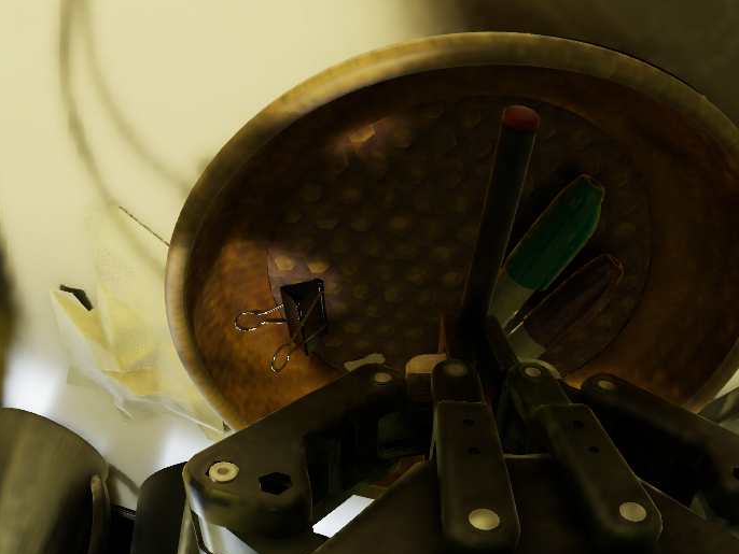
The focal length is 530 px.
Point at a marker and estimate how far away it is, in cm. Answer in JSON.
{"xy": [526, 342], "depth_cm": 23.8}
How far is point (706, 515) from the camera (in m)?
0.090
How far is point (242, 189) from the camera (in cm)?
19.0
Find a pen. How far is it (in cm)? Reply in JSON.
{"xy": [518, 139], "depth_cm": 11.5}
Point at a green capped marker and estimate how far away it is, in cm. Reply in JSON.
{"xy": [572, 211], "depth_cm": 18.9}
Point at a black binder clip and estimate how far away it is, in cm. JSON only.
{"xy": [303, 313], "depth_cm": 22.8}
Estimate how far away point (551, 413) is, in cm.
10.3
